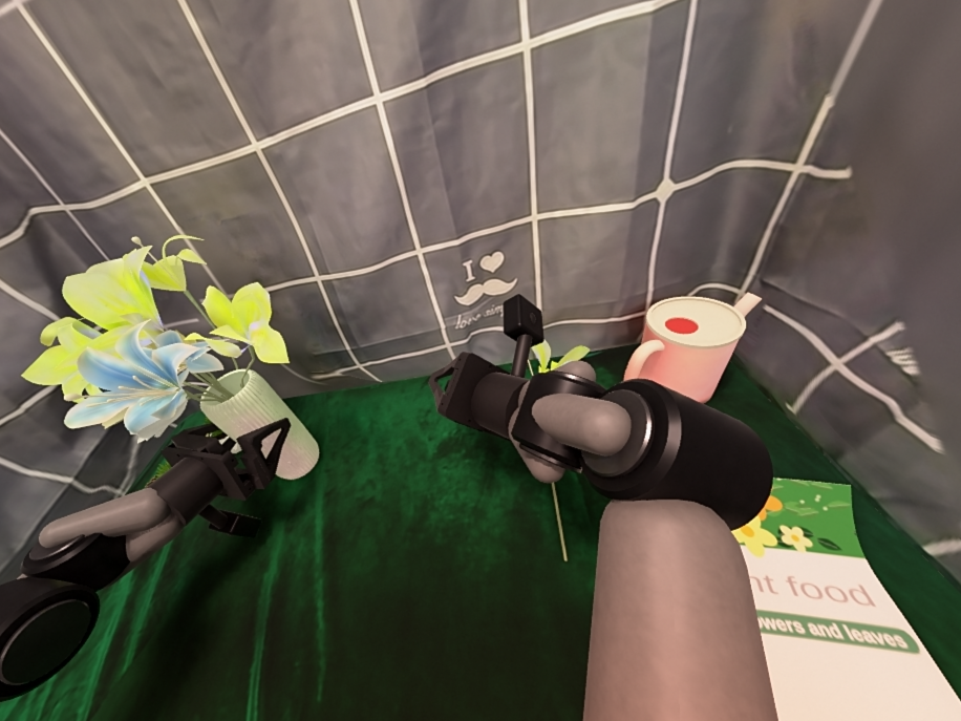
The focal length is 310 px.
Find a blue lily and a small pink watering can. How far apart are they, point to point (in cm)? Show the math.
Blue lily: pixel (141, 375), depth ≈ 31.0 cm
Small pink watering can: pixel (708, 329), depth ≈ 36.2 cm
Gap in the image plane ≈ 61.4 cm
Depth gap = 36.2 − 31.0 = 5.2 cm
Total distance = √(gap in the image plane² + depth gap²) = √(61.4² + 5.2²) = 61.6 cm
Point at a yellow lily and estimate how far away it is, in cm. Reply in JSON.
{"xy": [240, 313], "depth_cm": 34.5}
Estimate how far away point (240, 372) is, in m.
0.408
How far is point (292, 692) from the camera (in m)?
0.302
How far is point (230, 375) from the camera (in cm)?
40.9
